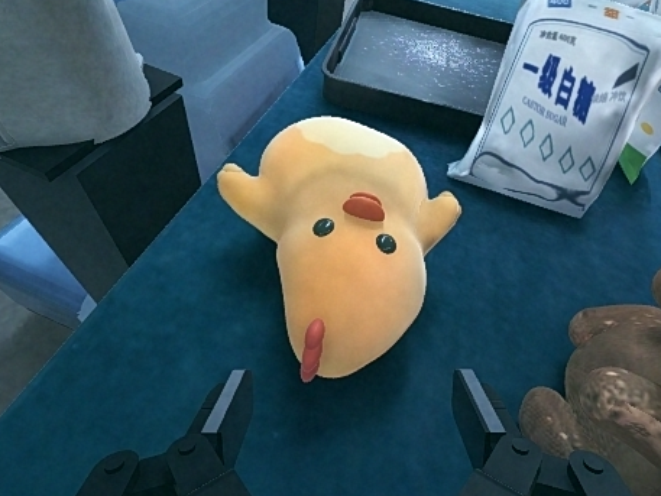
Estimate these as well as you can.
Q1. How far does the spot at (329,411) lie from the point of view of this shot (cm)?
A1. 24.0 cm

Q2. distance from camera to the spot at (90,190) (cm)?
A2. 34.3 cm

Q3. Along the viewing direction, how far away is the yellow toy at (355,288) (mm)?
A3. 198 mm

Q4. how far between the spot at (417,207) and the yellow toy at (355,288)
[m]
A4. 0.074 m

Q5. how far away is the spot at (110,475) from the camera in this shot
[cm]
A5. 11.3 cm

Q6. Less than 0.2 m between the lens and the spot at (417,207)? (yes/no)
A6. no

